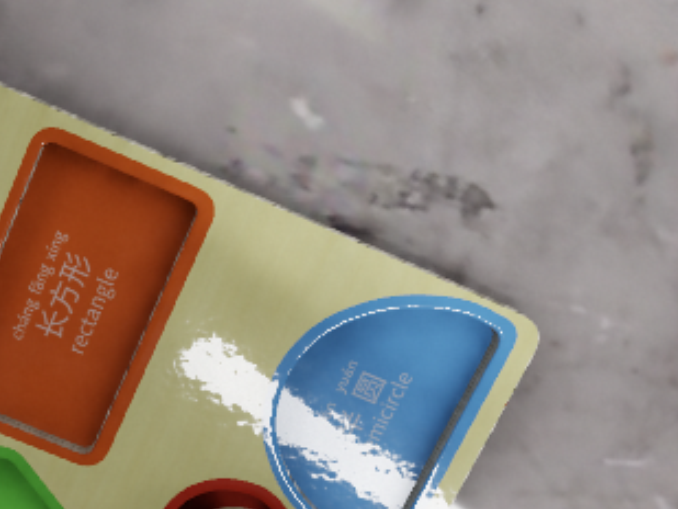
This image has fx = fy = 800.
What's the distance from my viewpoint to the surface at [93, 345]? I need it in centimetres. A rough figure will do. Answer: 15 centimetres
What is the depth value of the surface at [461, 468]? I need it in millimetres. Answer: 169 millimetres
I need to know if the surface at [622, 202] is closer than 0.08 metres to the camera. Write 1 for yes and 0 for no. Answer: 0
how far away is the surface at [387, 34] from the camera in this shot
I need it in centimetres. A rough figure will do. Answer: 16 centimetres
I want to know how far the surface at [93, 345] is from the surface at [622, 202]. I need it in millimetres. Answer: 108 millimetres
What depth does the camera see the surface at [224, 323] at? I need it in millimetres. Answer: 153 millimetres
